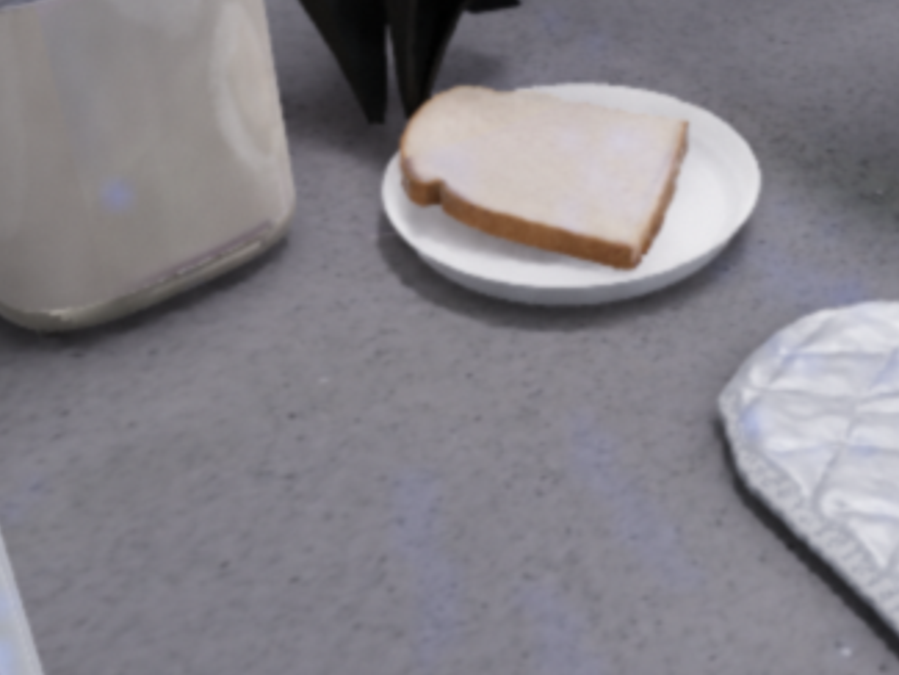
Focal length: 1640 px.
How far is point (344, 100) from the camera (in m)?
0.94
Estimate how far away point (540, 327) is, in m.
0.76
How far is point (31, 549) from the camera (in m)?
0.66
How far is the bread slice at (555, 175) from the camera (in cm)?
82.6
